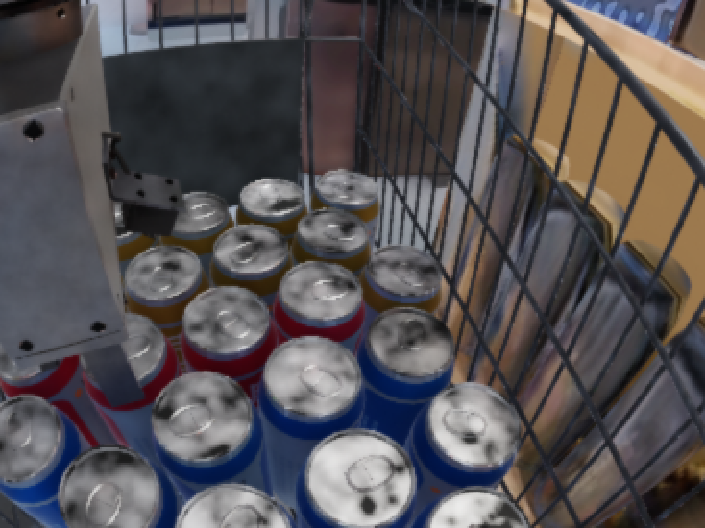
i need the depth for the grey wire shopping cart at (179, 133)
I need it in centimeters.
38.2 cm.
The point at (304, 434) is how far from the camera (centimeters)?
23.8 cm.
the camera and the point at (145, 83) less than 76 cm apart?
Yep.
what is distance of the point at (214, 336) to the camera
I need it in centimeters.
26.7 cm.
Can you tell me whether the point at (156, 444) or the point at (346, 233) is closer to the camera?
The point at (156, 444).
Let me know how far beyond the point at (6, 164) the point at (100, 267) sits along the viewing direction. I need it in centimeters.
3.2 cm.
